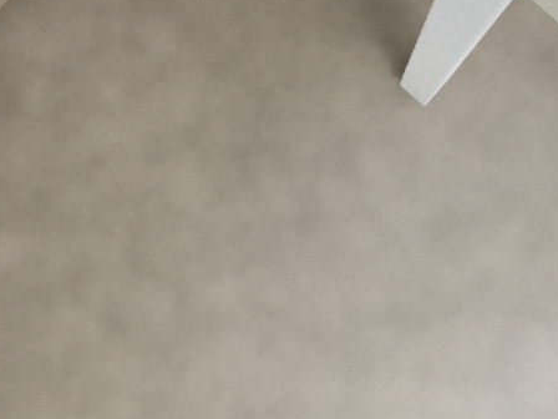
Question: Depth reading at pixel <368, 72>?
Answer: Roughly 103.5 cm from the viewpoint.

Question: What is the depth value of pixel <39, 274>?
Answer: Around 106.9 cm.

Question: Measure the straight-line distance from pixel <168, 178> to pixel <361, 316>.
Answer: Around 27.9 cm, point to point.

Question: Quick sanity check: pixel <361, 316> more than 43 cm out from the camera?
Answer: Yes.

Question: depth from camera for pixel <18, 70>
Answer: That's 106.8 cm.

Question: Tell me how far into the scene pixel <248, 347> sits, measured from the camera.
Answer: It's about 104.9 cm away.

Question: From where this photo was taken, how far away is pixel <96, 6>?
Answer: It's roughly 106.0 cm from the lens.

